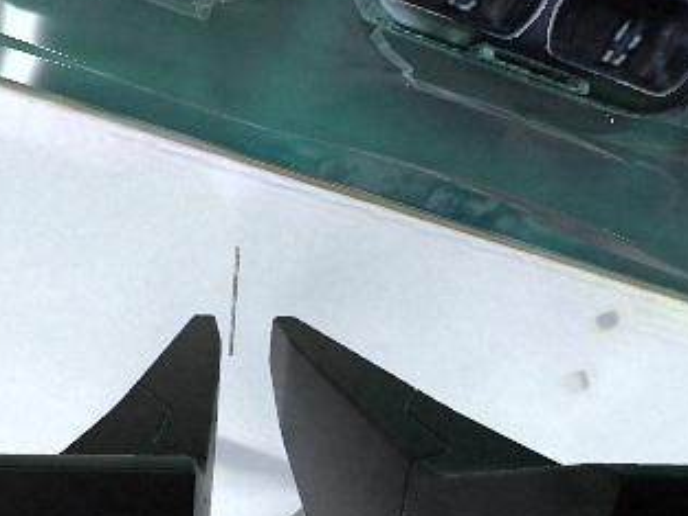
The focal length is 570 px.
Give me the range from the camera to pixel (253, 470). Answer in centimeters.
Roughly 13.7 centimeters from the viewpoint.
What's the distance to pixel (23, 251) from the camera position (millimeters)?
Estimated at 102 millimeters.
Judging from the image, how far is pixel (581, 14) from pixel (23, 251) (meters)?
It comes to 0.115 meters.
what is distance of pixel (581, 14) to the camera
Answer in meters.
Somewhere near 0.118 meters.
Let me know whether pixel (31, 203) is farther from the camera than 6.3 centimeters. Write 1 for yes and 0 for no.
1
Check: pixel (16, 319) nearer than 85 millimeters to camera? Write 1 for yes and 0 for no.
0
